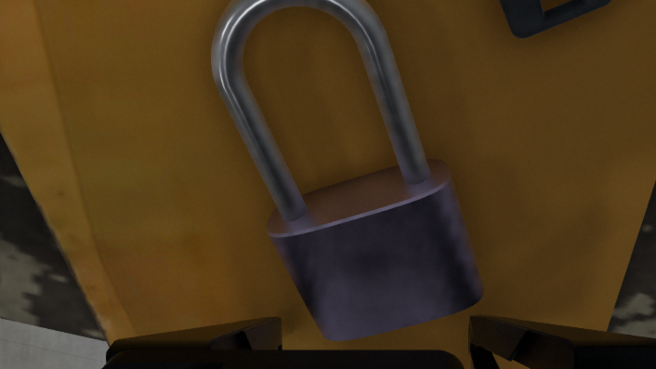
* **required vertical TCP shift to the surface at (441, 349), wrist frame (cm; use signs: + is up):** -1
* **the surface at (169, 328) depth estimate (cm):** 18
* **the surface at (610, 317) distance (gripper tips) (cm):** 8
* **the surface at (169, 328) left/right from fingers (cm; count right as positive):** -7
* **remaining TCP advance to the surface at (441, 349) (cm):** 1
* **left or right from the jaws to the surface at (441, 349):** right
